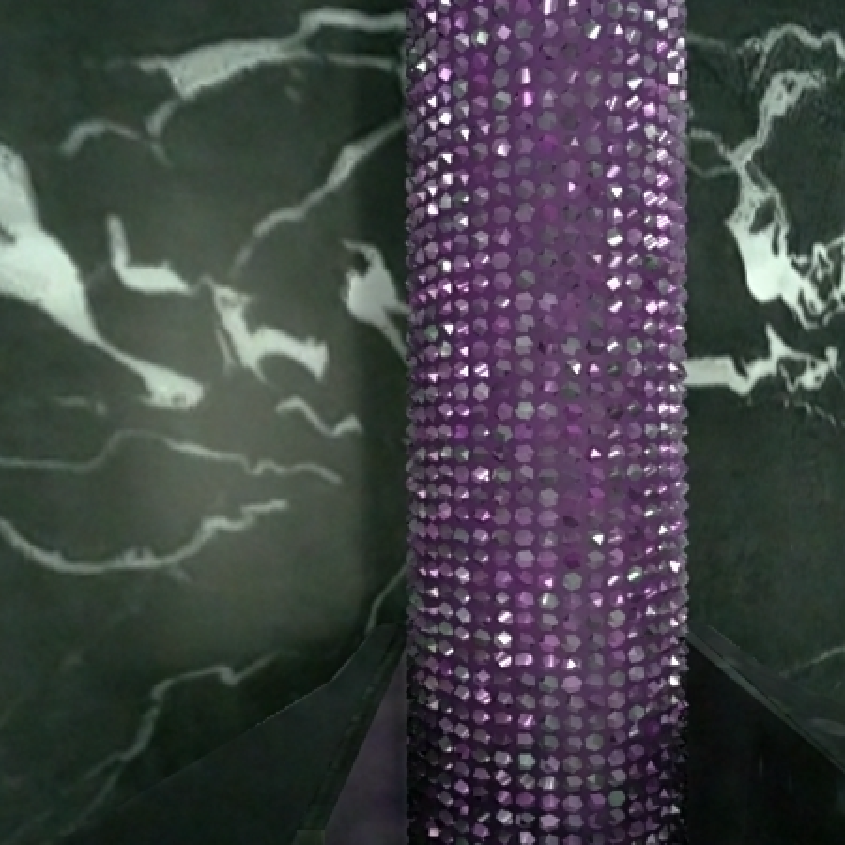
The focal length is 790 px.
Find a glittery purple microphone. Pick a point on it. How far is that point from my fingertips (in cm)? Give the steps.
Where the fingertips would meet: at (537, 716), depth ≈ 13.0 cm
Glittery purple microphone: at (545, 462), depth ≈ 9.3 cm
Ahead = object depth - fingertip depth = 9.3 - 13.0 = -3.7 cm
Right of the fingertips ≈ -0.2 cm
Down from the fingertips ≈ -3.9 cm
Straight-line distance = sqrt(ahead^2 + right^2 + down^2) = sqrt((-3.7)^2 + (-0.2)^2 + (-3.9)^2) = 5.4 cm
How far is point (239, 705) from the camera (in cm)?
12.8
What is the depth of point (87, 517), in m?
0.117
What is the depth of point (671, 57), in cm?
9.5
